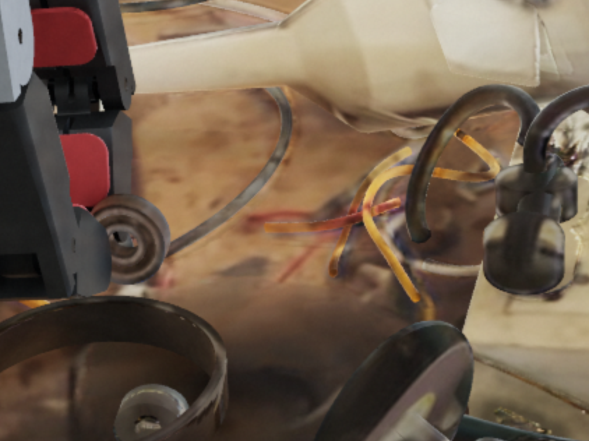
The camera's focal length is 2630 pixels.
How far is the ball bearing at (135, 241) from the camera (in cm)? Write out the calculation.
Actual span: about 3.5 cm
Endpoints: (122, 194), (146, 278)
Apparent span = sqrt((146 - 122)^2 + (278 - 194)^2) = 87 px
Depth = focal length * actual span / apparent span = 2630 * 3.5 / 87 = 105.8 cm
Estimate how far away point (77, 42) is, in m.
1.038
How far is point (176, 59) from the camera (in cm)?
125.2
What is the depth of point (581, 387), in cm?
104.0
